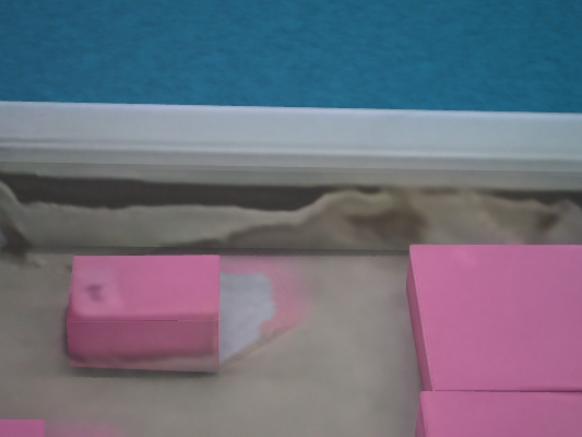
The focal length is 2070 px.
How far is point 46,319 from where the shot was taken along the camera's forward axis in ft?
2.87

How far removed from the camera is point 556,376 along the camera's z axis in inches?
32.49

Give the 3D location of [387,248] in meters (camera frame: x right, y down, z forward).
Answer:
(0.043, 0.014, 0.933)

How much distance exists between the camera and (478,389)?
81.7 centimetres

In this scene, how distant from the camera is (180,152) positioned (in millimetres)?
909

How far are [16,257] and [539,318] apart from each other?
0.23m

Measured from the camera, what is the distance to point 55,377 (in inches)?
33.23

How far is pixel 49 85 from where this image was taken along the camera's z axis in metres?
2.10

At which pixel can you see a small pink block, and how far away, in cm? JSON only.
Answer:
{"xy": [118, 317], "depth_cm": 83.7}

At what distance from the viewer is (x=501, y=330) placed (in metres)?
0.85

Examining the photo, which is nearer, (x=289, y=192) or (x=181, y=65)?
(x=289, y=192)

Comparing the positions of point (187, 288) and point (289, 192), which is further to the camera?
point (289, 192)

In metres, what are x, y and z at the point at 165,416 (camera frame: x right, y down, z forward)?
(-0.050, 0.079, 0.828)

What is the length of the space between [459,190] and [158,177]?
0.437 ft

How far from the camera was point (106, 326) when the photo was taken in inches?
32.95

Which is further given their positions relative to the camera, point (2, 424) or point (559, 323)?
point (559, 323)

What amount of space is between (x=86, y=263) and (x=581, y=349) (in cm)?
20.8

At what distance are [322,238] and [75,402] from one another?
0.15 metres
